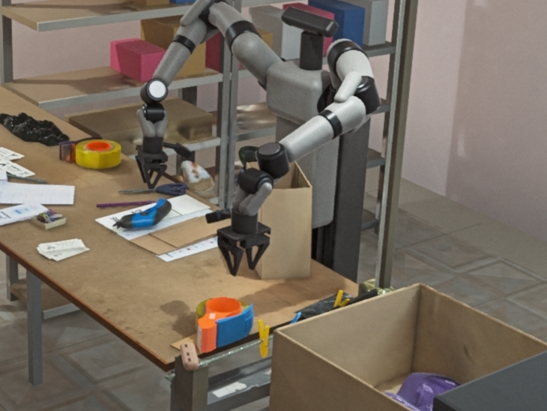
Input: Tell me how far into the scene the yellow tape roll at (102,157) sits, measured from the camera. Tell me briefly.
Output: Estimated at 11.2 ft.
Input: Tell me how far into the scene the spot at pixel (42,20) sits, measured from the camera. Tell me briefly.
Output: Estimated at 13.2 ft.
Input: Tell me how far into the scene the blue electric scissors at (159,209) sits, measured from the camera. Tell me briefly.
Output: Estimated at 10.1 ft.
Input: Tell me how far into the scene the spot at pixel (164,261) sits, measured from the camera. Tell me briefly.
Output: Estimated at 9.4 ft.
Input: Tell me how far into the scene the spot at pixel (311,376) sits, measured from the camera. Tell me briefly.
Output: Estimated at 7.8 ft.
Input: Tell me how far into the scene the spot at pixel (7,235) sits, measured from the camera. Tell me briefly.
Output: Estimated at 9.7 ft.
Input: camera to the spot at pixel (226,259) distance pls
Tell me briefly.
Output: Roughly 8.3 ft.
